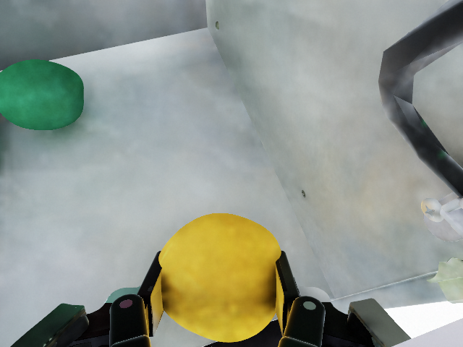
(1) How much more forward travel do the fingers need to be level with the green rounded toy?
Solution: Looks like 2.6 inches.
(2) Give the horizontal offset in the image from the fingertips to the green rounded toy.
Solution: Close to 4.9 inches left.
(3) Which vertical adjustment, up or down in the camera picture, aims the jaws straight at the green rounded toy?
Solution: Should be up.
